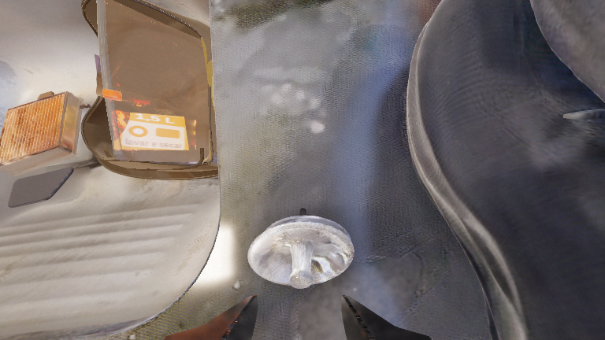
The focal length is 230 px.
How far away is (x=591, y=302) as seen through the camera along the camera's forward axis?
0.238 ft

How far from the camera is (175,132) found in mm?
293

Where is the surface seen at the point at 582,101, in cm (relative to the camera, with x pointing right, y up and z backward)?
(12.1, 3.0, -10.1)

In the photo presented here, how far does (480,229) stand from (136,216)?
38.7 centimetres

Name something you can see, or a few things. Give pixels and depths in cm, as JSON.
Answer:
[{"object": "sink strainer", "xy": [293, 243], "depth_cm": 13.0}]

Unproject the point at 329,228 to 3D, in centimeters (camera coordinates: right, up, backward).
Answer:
(1.3, -2.8, -11.3)

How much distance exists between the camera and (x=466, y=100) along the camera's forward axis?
0.362 ft

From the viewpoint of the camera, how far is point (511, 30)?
0.102 m

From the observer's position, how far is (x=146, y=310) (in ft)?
0.631

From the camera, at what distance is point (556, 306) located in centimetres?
8.5

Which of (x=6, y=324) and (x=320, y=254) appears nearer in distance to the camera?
(x=320, y=254)

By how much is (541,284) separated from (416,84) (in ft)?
0.361

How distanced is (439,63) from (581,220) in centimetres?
8.5

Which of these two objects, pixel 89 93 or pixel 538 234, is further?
pixel 89 93

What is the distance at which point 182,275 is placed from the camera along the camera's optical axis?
221 mm

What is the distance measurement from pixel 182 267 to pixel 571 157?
0.918ft

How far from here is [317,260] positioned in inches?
5.61
